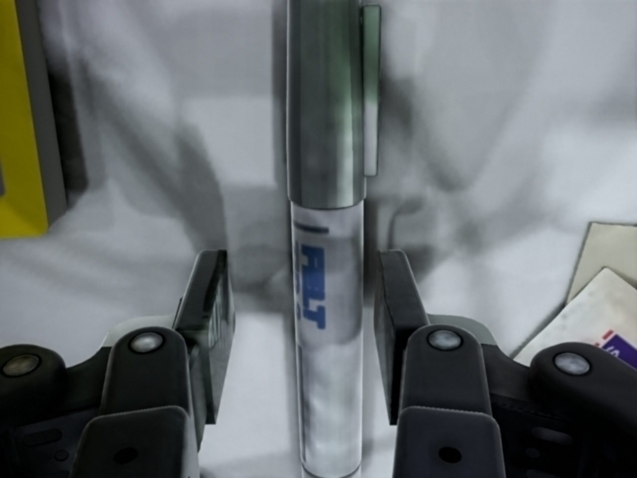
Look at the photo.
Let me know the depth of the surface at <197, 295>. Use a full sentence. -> In camera coordinates, the surface at <197, 295> has a depth of 114 mm.
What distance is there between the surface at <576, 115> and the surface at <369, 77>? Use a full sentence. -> Taking depth into account, the surface at <576, 115> and the surface at <369, 77> are 51 mm apart.
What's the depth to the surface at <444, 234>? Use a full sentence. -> Along the camera's viewing axis, the surface at <444, 234> is 144 mm out.
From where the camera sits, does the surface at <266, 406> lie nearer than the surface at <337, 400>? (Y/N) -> N
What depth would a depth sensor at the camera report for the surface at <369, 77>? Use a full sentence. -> In camera coordinates, the surface at <369, 77> has a depth of 117 mm.
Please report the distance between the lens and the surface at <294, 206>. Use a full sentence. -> The distance from the camera to the surface at <294, 206> comes out to 127 mm.
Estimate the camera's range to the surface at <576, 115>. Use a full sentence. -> Seen from the camera, the surface at <576, 115> lies at a depth of 132 mm.
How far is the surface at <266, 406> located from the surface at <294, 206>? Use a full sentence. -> Between the surface at <266, 406> and the surface at <294, 206>, the distance is 67 mm.
